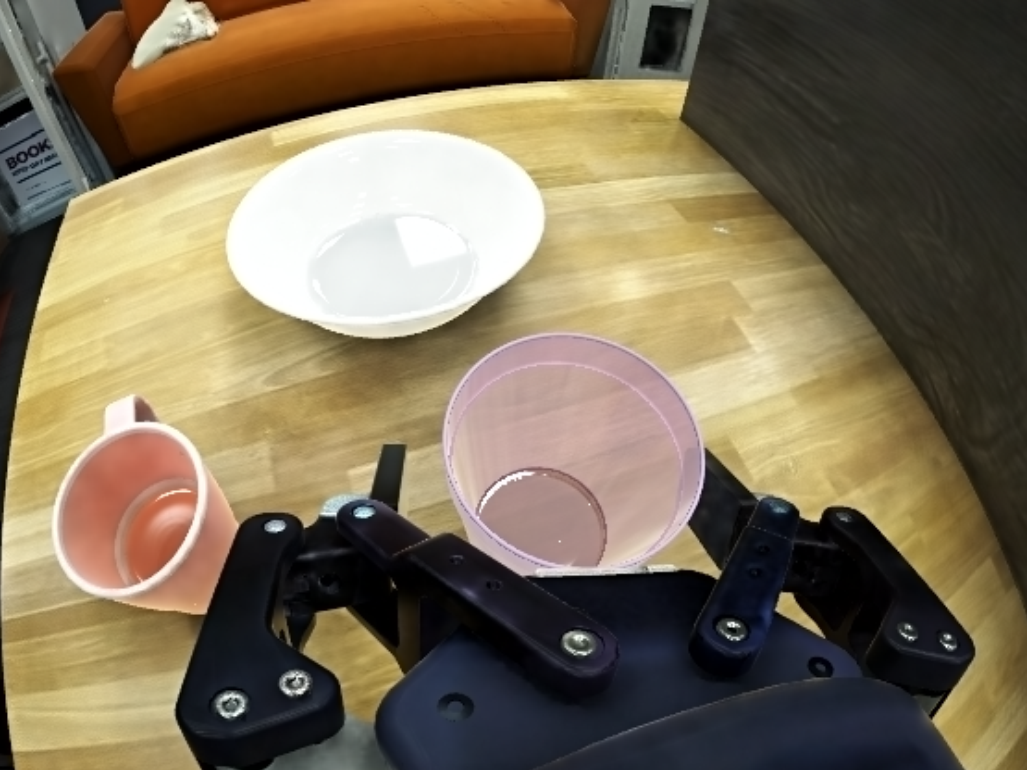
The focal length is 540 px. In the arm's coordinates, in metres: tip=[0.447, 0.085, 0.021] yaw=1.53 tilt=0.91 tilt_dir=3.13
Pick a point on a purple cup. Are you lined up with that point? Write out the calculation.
Purple cup: at (543, 458)
Spot straight below the gripper: (527, 509)
Error right in the picture ~ 0.006 m
Error up in the picture ~ 0.019 m
Picture right, in the arm's axes = (cos(yaw), sin(yaw)) = (cos(1.53), sin(1.53)) = (0.041, 0.999)
Picture up, in the arm's axes = (-sin(yaw), cos(yaw)) = (-0.999, 0.041)
Move = error right * picture right + error up * picture up = 0.006 * (0.041, 0.999) + 0.019 * (-0.999, 0.041) = (-0.019, 0.007) m
Target = tip + move = (0.447, 0.085) + (-0.019, 0.007) = (0.428, 0.092) m
Length of the move = sqrt((-0.019)**2 + 0.007**2) = 0.02025 m
Lined up (within 0.02 m)? 0.02025 >= 0.02, so no
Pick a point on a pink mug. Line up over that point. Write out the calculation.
Pink mug: at (163, 502)
Spot straight below the gripper: (527, 509)
Error right in the picture ~ -0.146 m
Error up in the picture ~ -0.008 m
Picture right, in the arm's axes = (cos(yaw), sin(yaw)) = (cos(1.53), sin(1.53)) = (0.041, 0.999)
Picture up, in the arm's axes = (-sin(yaw), cos(yaw)) = (-0.999, 0.041)
Move = error right * picture right + error up * picture up = -0.146 * (0.041, 0.999) + (-0.008) * (-0.999, 0.041) = (0.002, -0.146) m
Target = tip + move = (0.447, 0.085) + (0.002, -0.146) = (0.449, -0.061) m
Length of the move = sqrt(0.002**2 + (-0.146)**2) = 0.146 m
Lined up before moving (within 0.02 m)? 0.146 >= 0.02, so no
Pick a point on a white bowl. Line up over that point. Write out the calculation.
White bowl: at (469, 234)
Spot straight below the gripper: (527, 509)
Error right in the picture ~ -0.022 m
Error up in the picture ~ 0.164 m
Picture right, in the arm's axes = (cos(yaw), sin(yaw)) = (cos(1.53), sin(1.53)) = (0.041, 0.999)
Picture up, in the arm's axes = (-sin(yaw), cos(yaw)) = (-0.999, 0.041)
Move = error right * picture right + error up * picture up = -0.022 * (0.041, 0.999) + 0.164 * (-0.999, 0.041) = (-0.165, -0.015) m
Target = tip + move = (0.447, 0.085) + (-0.165, -0.015) = (0.282, 0.070) m
Length of the move = sqrt((-0.165)**2 + (-0.015)**2) = 0.166 m
Lined up before moving (within 0.02 m)? 0.166 >= 0.02, so no
